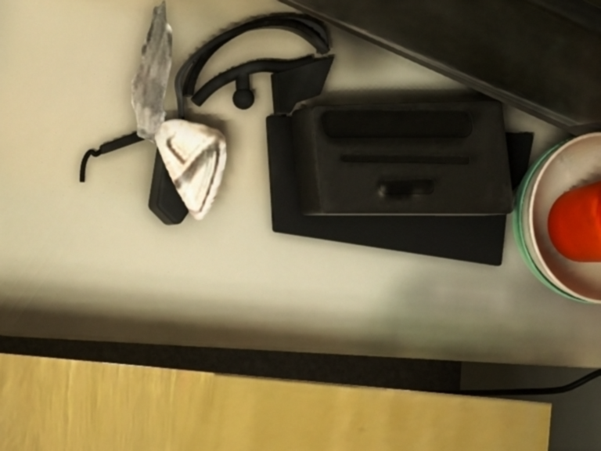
Q: Quick one: depth of the black case @ (461, 171)? No need to be exact.
A: The black case @ (461, 171) sits about 2.0 m away.
Q: How far are the spot at pixel (191, 377) and the headset @ (293, 84) from each other? No need to be exact.
A: Estimated: 0.3 m.
Q: From this vantage point, how far off is the headset @ (293, 84)? No need to be exact.
A: It's 2.0 m away.
Q: Along the viewing direction, how far away is the spot at pixel (271, 22)? No need to be exact.
A: It's 2.0 m away.
Q: Looking at this photo, what's the depth of the spot at pixel (334, 204)? No need to be exact.
A: It's roughly 2.0 m from the lens.
Q: What is the distance between the camera and the spot at pixel (191, 377)? No need to be exact.
A: About 1.8 m from the camera.
Q: what is distance of the spot at pixel (438, 418) to the camera
No need to be exact.
A: Roughly 1.9 m from the viewpoint.
Q: Distance of the spot at pixel (23, 55) from the lens? No need to be exact.
A: It's roughly 2.0 m from the lens.
